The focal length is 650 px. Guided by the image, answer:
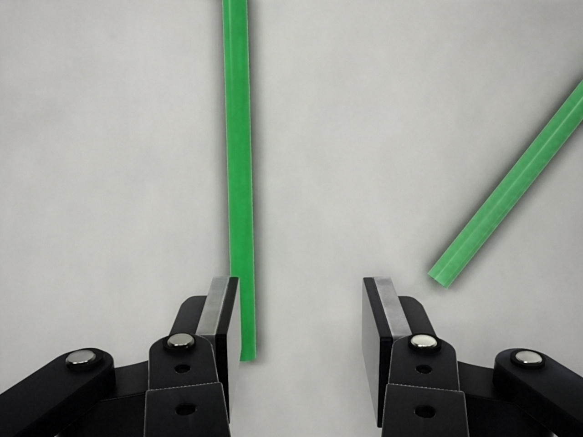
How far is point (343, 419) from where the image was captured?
22.4 cm

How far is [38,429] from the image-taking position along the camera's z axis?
0.106m

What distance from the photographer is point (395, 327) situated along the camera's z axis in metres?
0.141

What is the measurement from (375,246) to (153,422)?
135 millimetres

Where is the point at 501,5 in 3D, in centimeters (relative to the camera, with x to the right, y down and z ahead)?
(6.9, -7.0, 21.4)

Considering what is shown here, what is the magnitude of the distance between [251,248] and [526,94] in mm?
104

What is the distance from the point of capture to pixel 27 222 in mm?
217

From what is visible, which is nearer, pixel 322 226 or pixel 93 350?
pixel 93 350

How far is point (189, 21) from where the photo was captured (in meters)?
0.213

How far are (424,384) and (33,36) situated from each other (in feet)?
0.558

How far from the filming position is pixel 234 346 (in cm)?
15.5

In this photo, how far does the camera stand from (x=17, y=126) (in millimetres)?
214

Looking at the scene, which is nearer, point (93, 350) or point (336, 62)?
point (93, 350)

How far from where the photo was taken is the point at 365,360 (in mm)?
168

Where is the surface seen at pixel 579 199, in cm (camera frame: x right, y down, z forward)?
(9.7, -0.7, 21.9)

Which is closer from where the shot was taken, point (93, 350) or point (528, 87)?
point (93, 350)

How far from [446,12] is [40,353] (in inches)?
6.95
